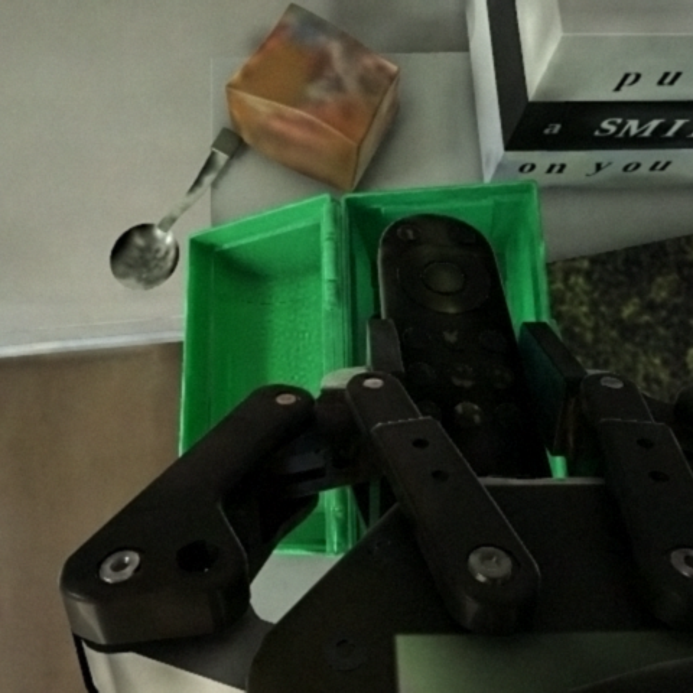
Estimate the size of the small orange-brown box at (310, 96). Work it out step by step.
True size ~ 7.5 cm
Edges: (248, 59), (382, 139)
Size in the image = sqrt((382 - 248)**2 + (139 - 59)**2) = 156 px
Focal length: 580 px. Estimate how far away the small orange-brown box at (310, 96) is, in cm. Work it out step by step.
Distance = focal length * true size / size in the image = 580 * 7.5 / 156 = 27.9 cm
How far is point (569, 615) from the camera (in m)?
0.072
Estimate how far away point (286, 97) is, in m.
0.275
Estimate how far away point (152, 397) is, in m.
0.873
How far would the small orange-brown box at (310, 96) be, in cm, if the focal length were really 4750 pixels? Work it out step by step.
Distance = focal length * true size / size in the image = 4750 * 7.5 / 156 = 228.4 cm
